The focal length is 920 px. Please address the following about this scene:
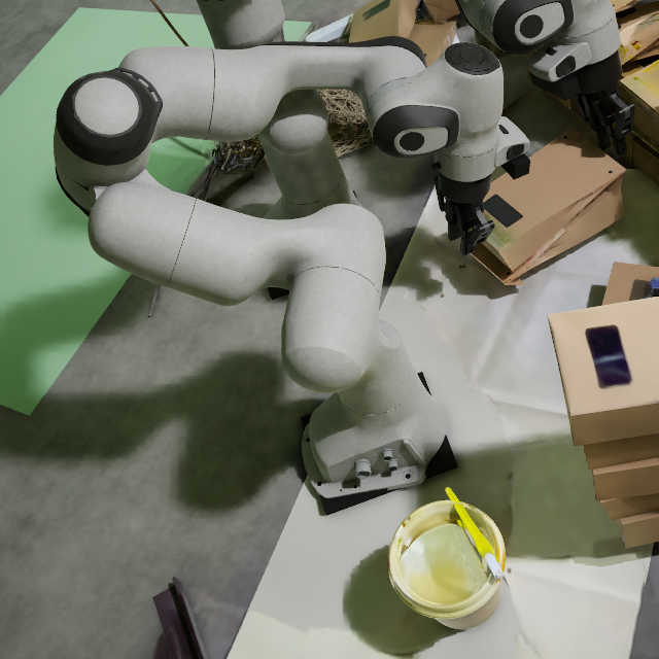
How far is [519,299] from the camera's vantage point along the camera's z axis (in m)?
1.46

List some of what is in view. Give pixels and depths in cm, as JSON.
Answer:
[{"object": "box", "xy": [640, 484], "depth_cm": 102.3}, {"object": "dark purplish metal beam", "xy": [176, 601], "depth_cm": 132.3}, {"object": "round container", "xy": [443, 585], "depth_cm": 110.2}]

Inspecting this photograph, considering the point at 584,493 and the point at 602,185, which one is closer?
the point at 584,493

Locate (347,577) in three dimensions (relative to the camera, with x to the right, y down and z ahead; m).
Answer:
(0.025, 0.342, 1.269)

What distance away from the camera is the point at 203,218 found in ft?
3.41

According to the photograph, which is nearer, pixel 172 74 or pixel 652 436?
pixel 652 436

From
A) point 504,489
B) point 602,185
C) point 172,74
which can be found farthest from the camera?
point 602,185

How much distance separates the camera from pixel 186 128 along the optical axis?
1.11 m

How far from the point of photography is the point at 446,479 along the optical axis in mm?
1312

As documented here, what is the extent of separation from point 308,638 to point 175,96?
722 millimetres

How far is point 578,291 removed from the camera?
4.703 feet

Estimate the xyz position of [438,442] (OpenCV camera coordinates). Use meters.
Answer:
(0.156, 0.162, 1.323)

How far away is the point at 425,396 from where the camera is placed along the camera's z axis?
1.29 m

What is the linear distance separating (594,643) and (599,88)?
76.2cm

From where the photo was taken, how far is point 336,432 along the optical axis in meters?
1.29

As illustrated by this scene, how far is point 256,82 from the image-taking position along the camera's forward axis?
1.10 m

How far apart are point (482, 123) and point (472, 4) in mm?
234

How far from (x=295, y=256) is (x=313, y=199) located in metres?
0.44
